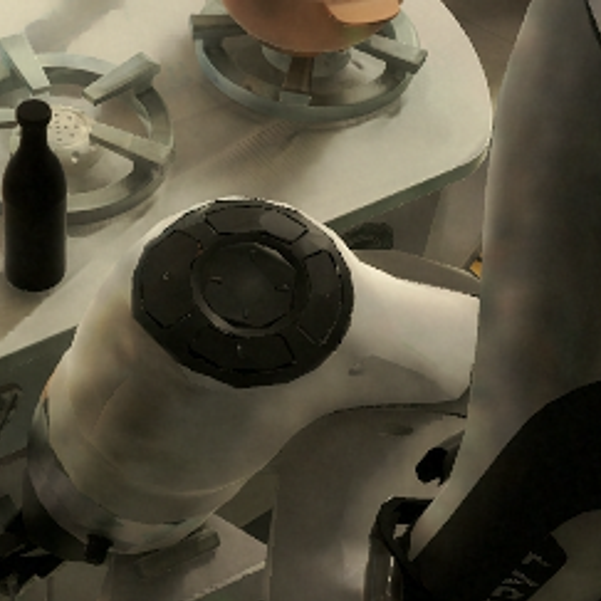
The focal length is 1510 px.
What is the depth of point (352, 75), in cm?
89.1
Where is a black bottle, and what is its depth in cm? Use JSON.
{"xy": [33, 161], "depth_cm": 72.0}
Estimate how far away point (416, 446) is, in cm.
51.8
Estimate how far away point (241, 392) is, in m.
0.480
